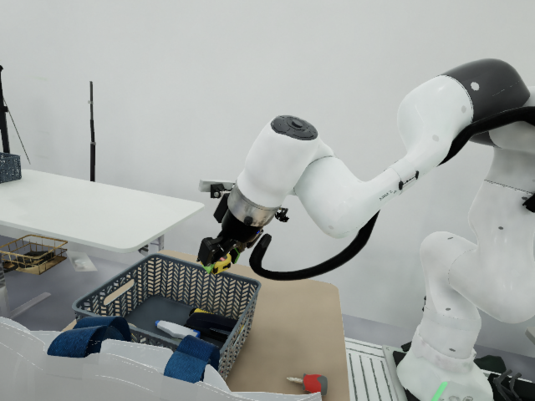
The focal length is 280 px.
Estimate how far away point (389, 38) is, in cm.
159.5
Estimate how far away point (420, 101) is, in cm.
44.8
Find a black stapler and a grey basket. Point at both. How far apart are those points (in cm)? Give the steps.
Black stapler: pixel (223, 327), depth ≈ 59.4 cm
Grey basket: pixel (155, 308), depth ≈ 68.1 cm
Difference across the image ≈ 18.1 cm
Depth difference = 68.1 - 59.4 = 8.7 cm
Straight-line distance = √(difference across the image² + depth difference²) = √(18.1² + 8.7²) = 20.1 cm
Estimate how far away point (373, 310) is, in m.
2.083
